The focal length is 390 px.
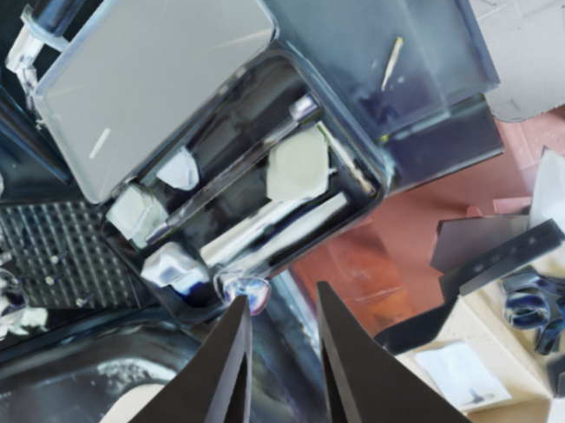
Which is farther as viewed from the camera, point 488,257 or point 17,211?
point 488,257

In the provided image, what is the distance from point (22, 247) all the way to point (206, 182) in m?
0.17

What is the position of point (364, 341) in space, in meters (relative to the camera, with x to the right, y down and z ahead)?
(0.016, 0.025, 0.075)

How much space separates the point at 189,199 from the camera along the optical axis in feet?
0.73

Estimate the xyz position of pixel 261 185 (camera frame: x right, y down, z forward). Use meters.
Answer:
(-0.010, -0.014, 0.210)

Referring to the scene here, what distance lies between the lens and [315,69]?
210 millimetres

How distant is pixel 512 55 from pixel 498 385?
1.683 ft

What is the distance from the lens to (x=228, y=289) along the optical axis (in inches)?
8.56

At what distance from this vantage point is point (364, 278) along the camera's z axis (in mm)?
1107

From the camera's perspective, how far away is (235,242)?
217 millimetres

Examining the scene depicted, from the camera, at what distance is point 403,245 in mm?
1035

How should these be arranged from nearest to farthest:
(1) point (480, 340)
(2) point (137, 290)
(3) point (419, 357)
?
(2) point (137, 290) < (1) point (480, 340) < (3) point (419, 357)

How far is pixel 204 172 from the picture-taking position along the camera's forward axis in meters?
0.22

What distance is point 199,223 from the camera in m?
0.23

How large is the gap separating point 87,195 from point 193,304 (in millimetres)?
94

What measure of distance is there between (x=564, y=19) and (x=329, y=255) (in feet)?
2.50

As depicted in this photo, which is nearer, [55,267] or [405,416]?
[405,416]
